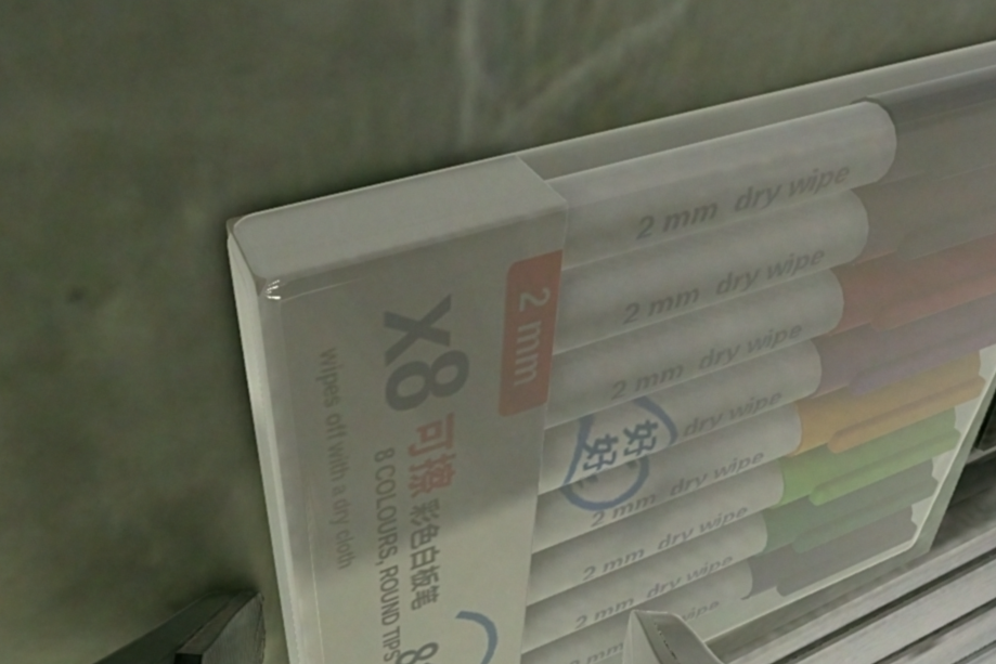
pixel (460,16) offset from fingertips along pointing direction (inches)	0.6
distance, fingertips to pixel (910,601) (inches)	6.3
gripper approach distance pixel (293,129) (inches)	0.3
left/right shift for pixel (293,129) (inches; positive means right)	-0.5
